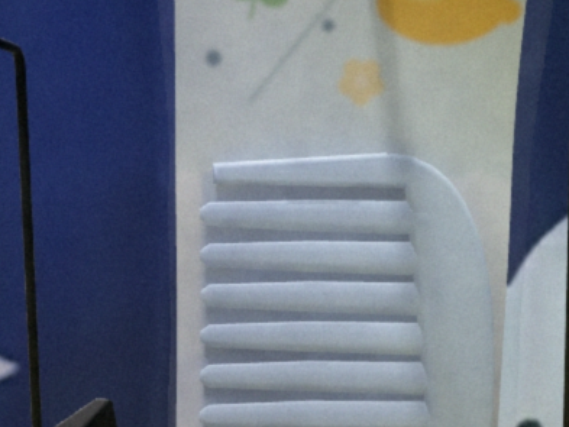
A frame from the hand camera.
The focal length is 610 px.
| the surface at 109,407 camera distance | 11.0 centimeters |
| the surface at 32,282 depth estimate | 25.4 centimeters |
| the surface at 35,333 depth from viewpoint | 25.7 centimeters |
